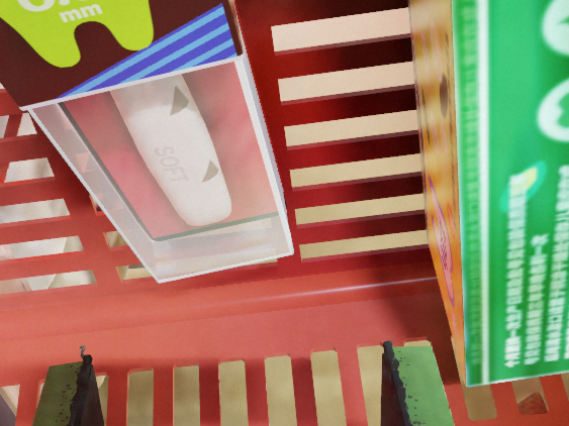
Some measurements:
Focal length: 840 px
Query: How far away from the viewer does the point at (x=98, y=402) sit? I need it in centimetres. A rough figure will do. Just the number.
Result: 15
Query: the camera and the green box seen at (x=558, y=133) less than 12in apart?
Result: yes
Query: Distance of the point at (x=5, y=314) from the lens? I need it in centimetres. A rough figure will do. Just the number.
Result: 26
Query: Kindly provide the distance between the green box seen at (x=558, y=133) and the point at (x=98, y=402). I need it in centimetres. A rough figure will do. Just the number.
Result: 10
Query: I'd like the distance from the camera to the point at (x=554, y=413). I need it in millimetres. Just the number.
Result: 232
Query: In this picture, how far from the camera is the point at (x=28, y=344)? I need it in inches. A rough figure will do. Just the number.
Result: 10
